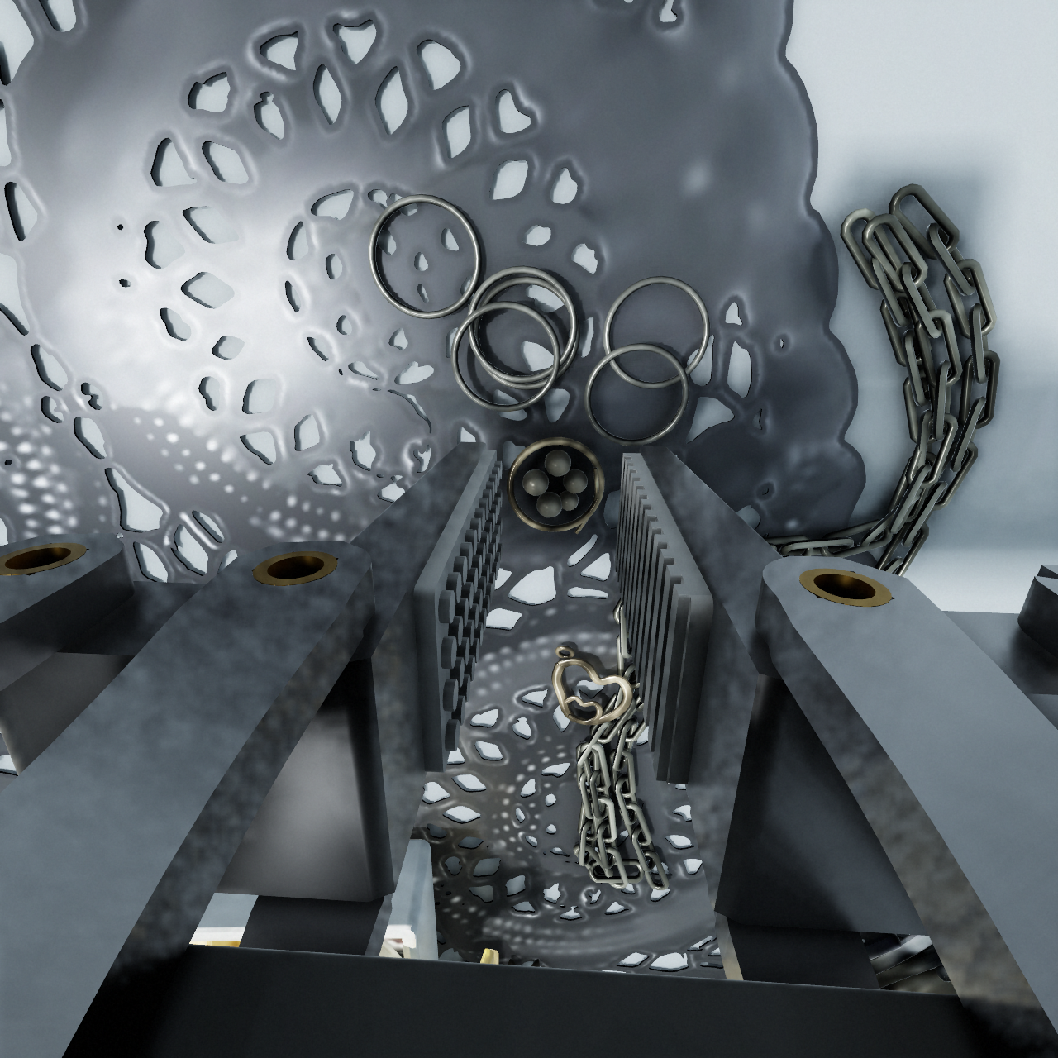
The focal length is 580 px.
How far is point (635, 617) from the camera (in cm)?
8.0
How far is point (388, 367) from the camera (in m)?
0.116
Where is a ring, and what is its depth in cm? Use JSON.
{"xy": [658, 279], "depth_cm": 11.0}
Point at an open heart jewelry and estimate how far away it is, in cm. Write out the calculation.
Location: (564, 700)
Edge pixels: (552, 673), (623, 713)
Apparent span = sqrt((623 - 552)^2 + (713 - 673)^2) = 81 px
Real span ≈ 2.0 cm
Distance = focal length * real span / apparent span = 580 * 2.0 / 81 = 14.3 cm
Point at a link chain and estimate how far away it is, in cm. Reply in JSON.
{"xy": [938, 423], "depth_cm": 11.9}
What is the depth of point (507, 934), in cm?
17.7
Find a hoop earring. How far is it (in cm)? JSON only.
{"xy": [556, 502], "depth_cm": 12.2}
